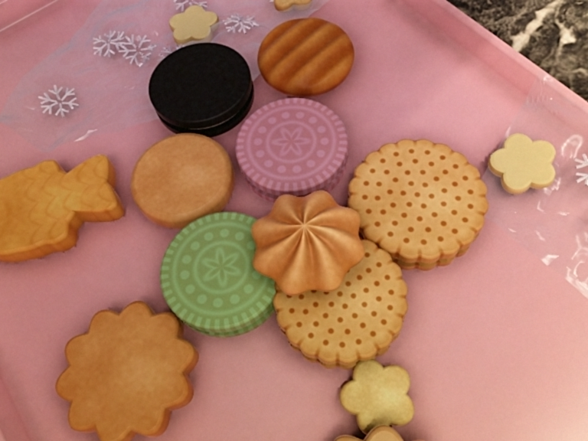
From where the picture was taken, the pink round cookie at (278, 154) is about 19 cm away.
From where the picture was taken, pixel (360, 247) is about 16 cm away.
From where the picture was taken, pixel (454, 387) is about 16 cm away.
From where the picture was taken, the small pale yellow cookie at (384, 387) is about 15 cm away.
